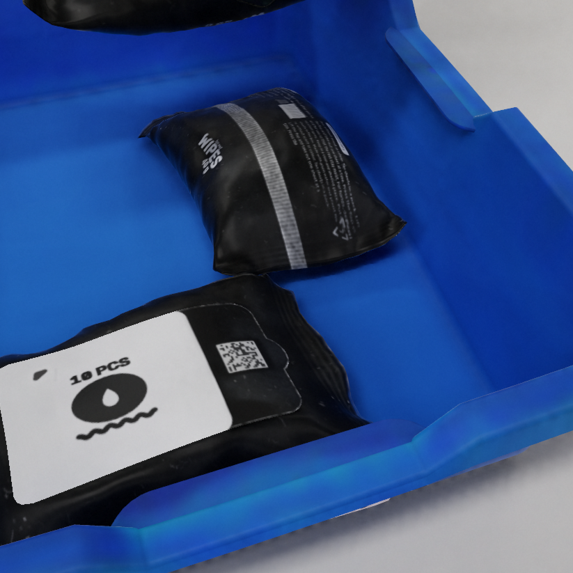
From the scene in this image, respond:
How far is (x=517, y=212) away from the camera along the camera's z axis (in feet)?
0.806

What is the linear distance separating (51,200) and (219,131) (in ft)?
0.283

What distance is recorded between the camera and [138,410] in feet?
0.744

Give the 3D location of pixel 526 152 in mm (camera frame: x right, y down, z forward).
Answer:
(78, -44, 240)

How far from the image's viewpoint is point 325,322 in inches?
11.52

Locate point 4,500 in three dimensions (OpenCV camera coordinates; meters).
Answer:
(-0.080, 0.060, 0.212)

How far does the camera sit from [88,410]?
0.747 feet

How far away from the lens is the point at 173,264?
31.5 centimetres

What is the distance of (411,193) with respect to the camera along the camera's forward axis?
0.316m

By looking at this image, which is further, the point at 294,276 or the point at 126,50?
the point at 126,50

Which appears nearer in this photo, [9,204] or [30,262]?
[30,262]

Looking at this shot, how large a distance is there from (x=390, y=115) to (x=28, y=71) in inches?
7.59

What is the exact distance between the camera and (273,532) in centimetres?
16.8

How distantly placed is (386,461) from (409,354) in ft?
0.356

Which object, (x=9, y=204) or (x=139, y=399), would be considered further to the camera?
(x=9, y=204)

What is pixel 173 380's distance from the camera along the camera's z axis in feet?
0.772

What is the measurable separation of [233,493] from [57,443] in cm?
7.3

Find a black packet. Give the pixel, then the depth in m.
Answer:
[289, 163], 0.305 m
